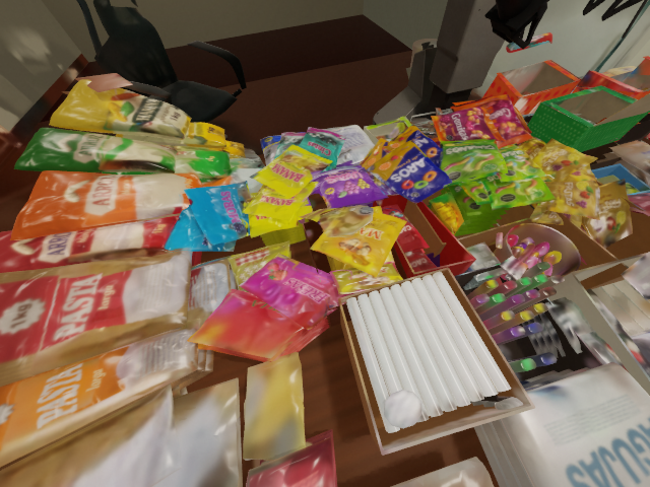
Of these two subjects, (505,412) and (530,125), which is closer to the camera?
(505,412)

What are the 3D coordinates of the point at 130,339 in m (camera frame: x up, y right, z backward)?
(-0.140, -0.283, -0.332)

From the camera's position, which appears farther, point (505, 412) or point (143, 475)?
point (143, 475)

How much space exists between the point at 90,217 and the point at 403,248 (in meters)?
0.56

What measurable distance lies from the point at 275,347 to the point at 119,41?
71.13 inches

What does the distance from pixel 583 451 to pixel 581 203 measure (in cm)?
39.9

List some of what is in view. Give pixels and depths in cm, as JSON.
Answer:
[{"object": "plastic food bag", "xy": [215, 464], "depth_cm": 29.1}, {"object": "yellow candy bag", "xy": [361, 246], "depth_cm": 36.0}, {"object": "green gummy bag", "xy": [484, 155], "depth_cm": 46.1}, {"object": "red rice bag", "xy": [119, 240], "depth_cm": 40.5}, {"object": "pasta bag", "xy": [59, 396], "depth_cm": 29.1}]

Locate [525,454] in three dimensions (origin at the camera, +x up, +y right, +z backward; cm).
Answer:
(-21.8, 20.7, -23.6)

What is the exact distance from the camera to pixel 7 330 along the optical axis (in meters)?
0.32

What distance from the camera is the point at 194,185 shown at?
495 mm

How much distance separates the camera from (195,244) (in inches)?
17.30

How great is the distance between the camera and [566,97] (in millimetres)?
516

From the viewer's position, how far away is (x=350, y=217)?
1.278 feet

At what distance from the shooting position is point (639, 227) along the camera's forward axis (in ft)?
1.36

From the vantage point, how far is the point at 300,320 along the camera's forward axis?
1.094 ft

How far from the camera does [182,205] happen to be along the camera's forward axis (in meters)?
0.46

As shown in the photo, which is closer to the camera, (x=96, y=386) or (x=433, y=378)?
(x=433, y=378)

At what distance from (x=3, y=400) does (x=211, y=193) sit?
0.40 m
